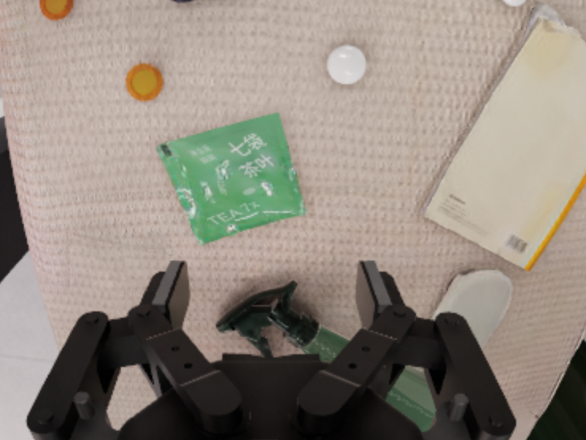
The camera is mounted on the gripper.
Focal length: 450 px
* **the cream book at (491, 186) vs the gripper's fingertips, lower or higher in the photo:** Higher.
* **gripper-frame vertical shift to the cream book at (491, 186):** 1.5 centimetres down.
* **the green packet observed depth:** 35.3 centimetres.
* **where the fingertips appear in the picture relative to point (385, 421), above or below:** Above.
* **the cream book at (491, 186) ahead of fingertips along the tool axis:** 16.5 centimetres.
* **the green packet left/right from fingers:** 4.3 centimetres to the left.
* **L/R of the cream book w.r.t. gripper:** Right.
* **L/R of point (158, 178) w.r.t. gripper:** Left.
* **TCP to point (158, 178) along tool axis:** 16.5 centimetres.
